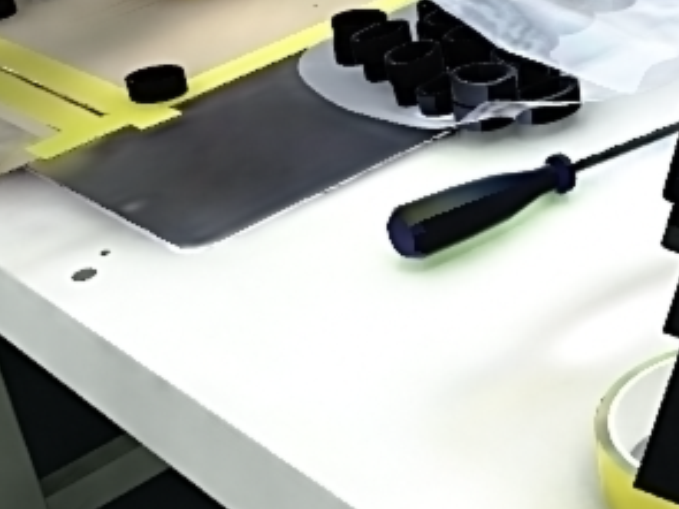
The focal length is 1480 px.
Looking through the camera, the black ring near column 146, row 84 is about 33.8 inches away.
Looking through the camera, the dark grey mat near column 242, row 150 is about 30.8 inches away.
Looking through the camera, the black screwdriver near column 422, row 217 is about 24.7 inches away.
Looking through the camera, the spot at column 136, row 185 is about 30.2 inches away.
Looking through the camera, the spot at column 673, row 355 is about 19.8 inches away.
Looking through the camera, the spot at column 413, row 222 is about 24.7 inches away.
